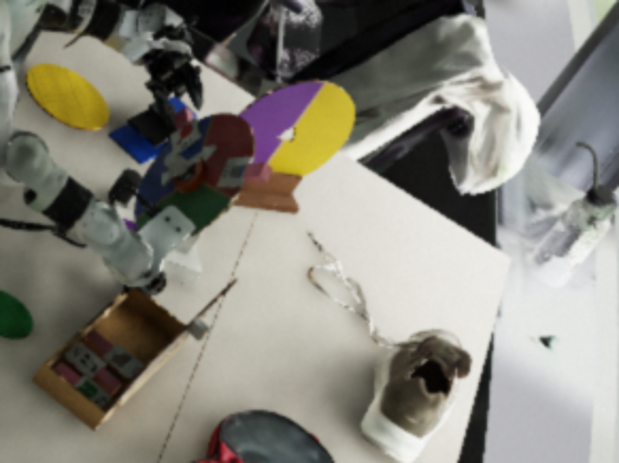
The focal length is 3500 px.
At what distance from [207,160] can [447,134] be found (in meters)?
0.968

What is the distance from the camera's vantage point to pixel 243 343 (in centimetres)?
470.2

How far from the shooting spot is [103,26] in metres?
4.845

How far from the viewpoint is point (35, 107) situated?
15.920 ft

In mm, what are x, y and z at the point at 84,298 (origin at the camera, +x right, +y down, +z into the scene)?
(-296, 88, 4578)

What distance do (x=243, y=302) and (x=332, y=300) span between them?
0.576ft

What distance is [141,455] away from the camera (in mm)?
4395

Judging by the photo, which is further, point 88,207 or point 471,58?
point 471,58

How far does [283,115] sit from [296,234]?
187mm

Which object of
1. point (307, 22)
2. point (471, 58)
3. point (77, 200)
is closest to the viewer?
point (77, 200)

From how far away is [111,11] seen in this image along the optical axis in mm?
4847

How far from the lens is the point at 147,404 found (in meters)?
4.482

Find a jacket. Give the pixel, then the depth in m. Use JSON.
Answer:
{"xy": [422, 77], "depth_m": 5.505}

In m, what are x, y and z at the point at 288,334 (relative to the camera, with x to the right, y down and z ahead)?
(-0.029, 0.141, 4.776)

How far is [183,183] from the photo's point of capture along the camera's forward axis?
4.645 m

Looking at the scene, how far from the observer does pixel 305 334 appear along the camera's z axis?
4799mm

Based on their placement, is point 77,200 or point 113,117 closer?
point 77,200

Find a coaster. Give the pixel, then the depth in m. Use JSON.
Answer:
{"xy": [9, 326], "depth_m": 4.435}

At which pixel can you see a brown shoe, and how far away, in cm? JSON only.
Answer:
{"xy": [420, 381], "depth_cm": 465.6}

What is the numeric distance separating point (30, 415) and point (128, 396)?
0.167 metres
